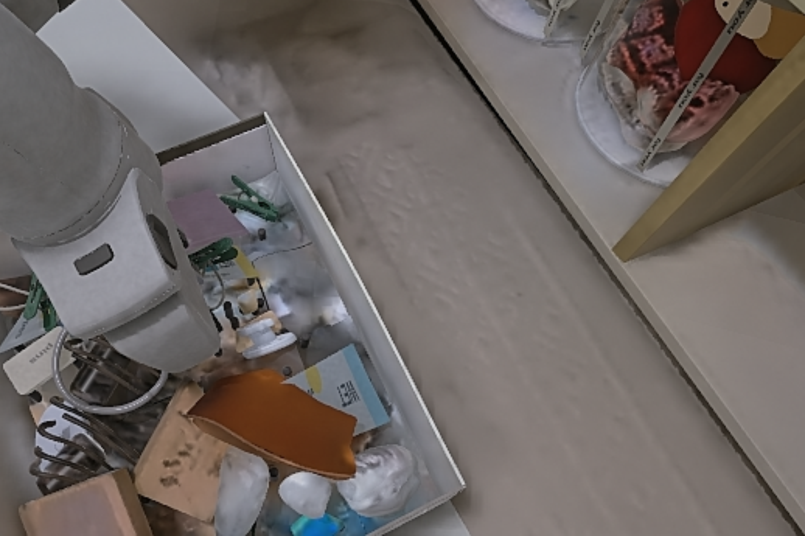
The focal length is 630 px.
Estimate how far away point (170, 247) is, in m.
0.351
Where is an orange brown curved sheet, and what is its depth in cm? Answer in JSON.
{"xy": [289, 434], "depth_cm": 43.0}
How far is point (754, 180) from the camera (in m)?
0.506
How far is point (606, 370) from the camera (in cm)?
54.0
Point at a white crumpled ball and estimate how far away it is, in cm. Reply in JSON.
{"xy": [386, 465], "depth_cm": 43.1}
